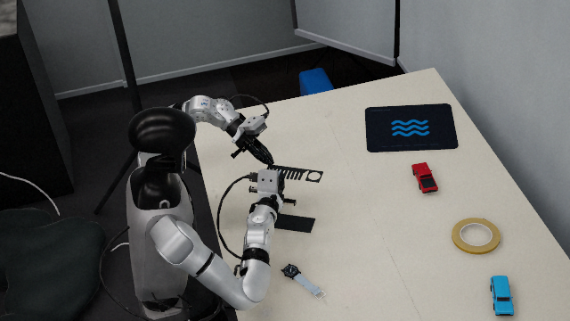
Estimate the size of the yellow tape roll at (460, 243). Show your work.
Actual size ≈ 11.7 cm
Edge pixels: (451, 236), (500, 236)
Apparent size = 500 − 451 = 49 px
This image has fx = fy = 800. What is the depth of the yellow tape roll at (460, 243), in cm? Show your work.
Depth = focal length × actual size / apparent size = 800 × 11.7 / 49 = 191.0 cm
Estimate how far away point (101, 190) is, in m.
3.419
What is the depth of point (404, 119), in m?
2.354
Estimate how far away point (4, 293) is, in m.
3.018
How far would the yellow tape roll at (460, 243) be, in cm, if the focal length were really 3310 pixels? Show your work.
Depth = focal length × actual size / apparent size = 3310 × 11.7 / 49 = 790.3 cm
